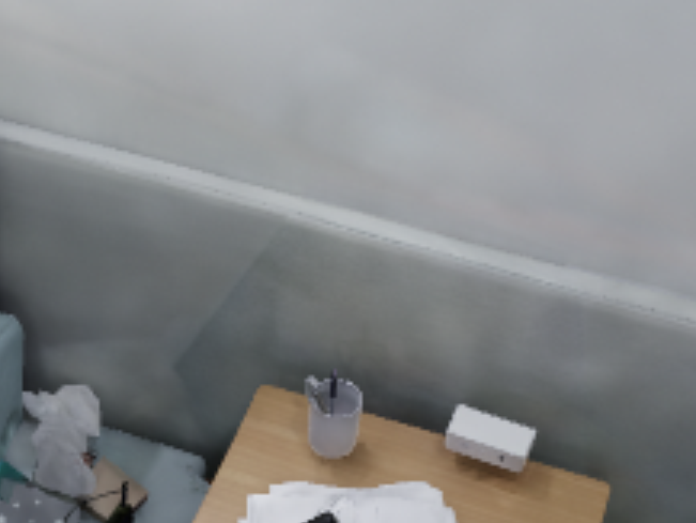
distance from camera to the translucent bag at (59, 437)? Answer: Approximately 3.00 metres.
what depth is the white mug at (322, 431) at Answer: Around 2.76 metres.
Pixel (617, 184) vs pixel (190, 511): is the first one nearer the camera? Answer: yes
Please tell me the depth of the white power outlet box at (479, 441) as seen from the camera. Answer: It's roughly 2.77 metres from the lens.
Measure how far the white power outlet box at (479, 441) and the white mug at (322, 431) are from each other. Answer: roughly 0.27 metres
